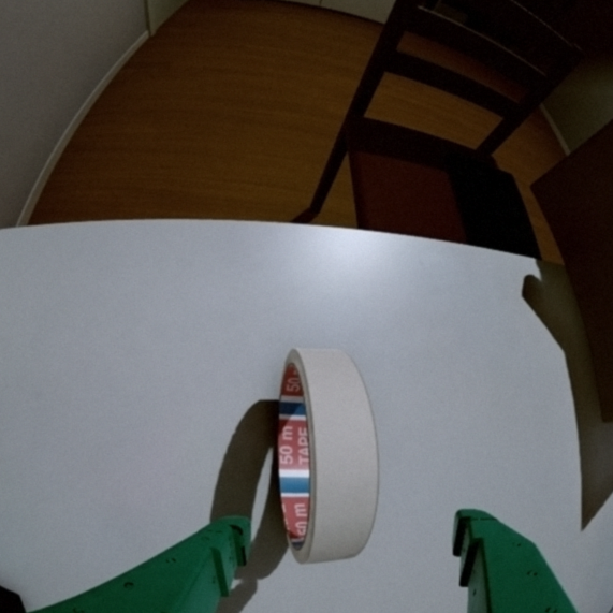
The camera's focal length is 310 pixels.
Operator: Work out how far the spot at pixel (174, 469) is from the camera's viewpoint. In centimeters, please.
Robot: The z-distance from the camera to the spot at pixel (174, 469) is 14.4 centimeters.
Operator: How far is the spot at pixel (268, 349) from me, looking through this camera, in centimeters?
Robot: The distance from the camera to the spot at pixel (268, 349) comes out to 17.5 centimeters.
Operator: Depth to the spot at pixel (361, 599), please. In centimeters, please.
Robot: The range from the camera to the spot at pixel (361, 599) is 13.7 centimeters.
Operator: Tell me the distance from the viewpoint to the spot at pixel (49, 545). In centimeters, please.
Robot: The camera is separated from the spot at pixel (49, 545) by 10.6 centimeters.
